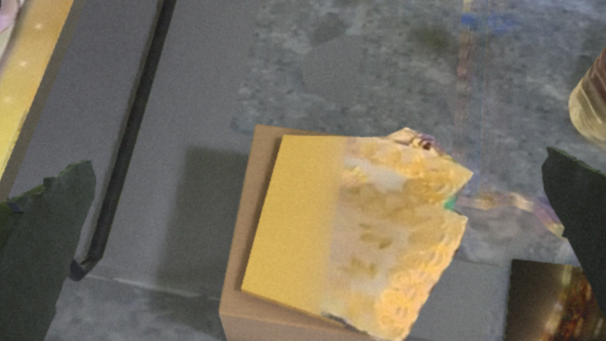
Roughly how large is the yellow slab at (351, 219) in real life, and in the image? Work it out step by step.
Actual size: about 12.3 cm
Edges: (267, 191), (455, 254)
Size in the image = sqrt((455 - 267)^2 + (254 - 191)^2) = 198 px
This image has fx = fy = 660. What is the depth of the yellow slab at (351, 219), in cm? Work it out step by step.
Depth = focal length * actual size / size in the image = 660 * 12.3 / 198 = 41.0 cm
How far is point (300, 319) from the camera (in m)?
0.40
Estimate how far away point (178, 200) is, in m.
0.52
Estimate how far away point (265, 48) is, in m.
0.59
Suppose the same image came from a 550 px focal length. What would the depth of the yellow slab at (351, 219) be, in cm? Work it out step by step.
Depth = focal length * actual size / size in the image = 550 * 12.3 / 198 = 34.2 cm
